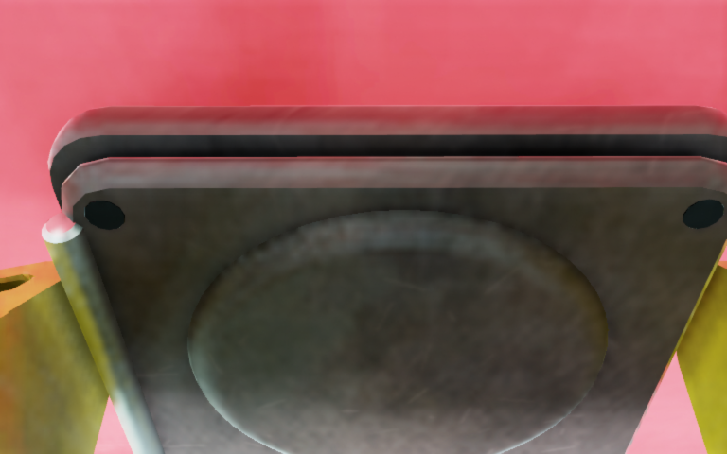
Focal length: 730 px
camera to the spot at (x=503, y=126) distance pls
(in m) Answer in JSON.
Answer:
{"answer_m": 0.067}
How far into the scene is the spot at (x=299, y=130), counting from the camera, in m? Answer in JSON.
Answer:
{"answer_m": 0.067}
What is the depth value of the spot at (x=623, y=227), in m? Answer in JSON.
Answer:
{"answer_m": 0.069}
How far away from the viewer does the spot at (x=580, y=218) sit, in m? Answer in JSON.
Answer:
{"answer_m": 0.068}
